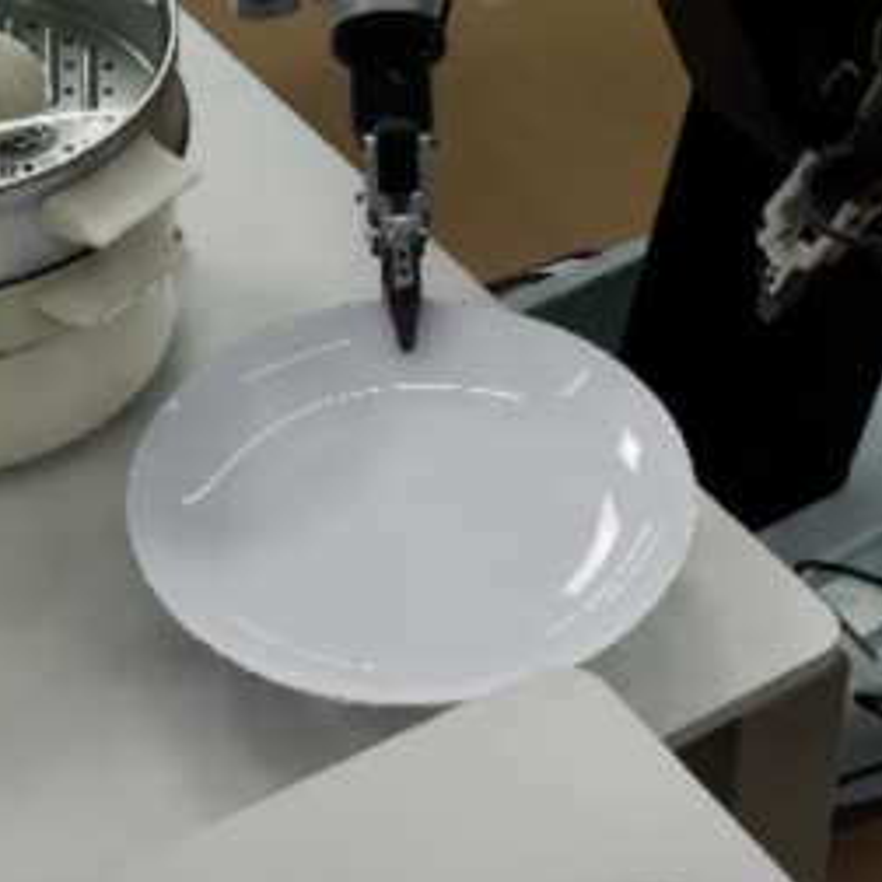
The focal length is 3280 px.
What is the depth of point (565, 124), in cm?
333.4
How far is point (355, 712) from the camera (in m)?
1.756
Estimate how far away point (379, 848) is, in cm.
141.7
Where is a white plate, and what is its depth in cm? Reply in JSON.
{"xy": [404, 498], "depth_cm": 180.3}
